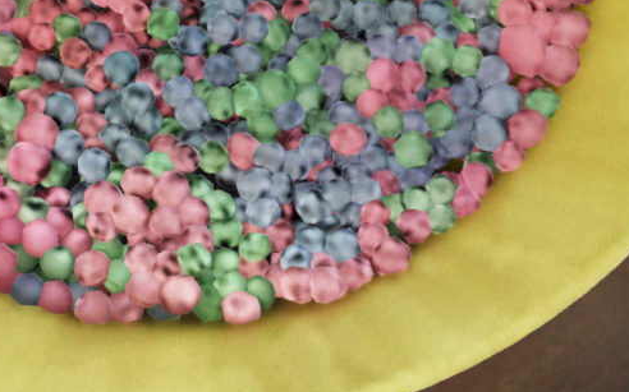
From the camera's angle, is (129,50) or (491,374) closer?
(129,50)

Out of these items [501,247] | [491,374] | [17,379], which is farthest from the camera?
[491,374]

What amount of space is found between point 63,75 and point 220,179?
0.029m

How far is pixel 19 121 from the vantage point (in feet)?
0.557

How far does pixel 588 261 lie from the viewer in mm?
145

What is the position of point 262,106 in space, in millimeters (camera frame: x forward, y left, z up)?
(178, 8, 14)

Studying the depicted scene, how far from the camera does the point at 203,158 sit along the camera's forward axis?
17.4cm

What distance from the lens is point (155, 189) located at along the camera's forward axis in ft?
0.556

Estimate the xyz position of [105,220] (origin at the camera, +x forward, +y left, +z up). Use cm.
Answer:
(16.7, 3.0, -0.4)

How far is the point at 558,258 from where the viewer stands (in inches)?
5.89

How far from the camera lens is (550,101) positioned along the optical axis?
0.179m

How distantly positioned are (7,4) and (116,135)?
2.6 centimetres

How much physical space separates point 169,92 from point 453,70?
0.045 metres

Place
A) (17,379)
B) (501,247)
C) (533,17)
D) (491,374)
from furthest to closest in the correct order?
1. (491,374)
2. (533,17)
3. (501,247)
4. (17,379)

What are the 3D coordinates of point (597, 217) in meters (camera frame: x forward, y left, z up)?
(0.152, -0.037, -0.003)

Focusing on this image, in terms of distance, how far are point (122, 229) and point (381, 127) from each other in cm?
4.2

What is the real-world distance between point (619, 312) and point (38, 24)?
0.377 feet

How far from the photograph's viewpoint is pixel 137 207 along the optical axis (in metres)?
0.167

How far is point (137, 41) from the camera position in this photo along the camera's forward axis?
0.181m

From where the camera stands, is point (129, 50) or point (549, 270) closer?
point (549, 270)

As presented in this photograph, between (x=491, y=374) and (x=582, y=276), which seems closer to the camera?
(x=582, y=276)

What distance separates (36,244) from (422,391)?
0.253ft

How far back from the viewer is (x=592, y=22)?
184 millimetres
